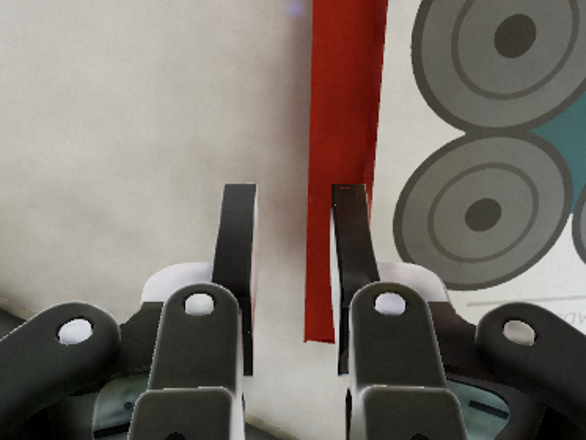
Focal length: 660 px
(1) Tell me if pixel (366,376) is nearer to the camera than 0.05 meters.
A) Yes
B) No
Solution: B)
(2) Please report the distance between the lens and pixel (228,357).
A) 0.199 meters
B) 0.093 meters
C) 0.043 meters
Solution: B)
(3) closest to cam between pixel (379,271) and pixel (8,288)?
A) pixel (8,288)
B) pixel (379,271)
Solution: B)
(4) Distance between pixel (8,288) and pixel (360,7) please
A) 0.074 meters
B) 0.145 meters
Solution: B)
(5) How far apart are pixel (346,211) and pixel (366,376) in real space, point to point?
A) 0.048 meters
B) 0.027 meters
C) 0.016 meters
Solution: A)
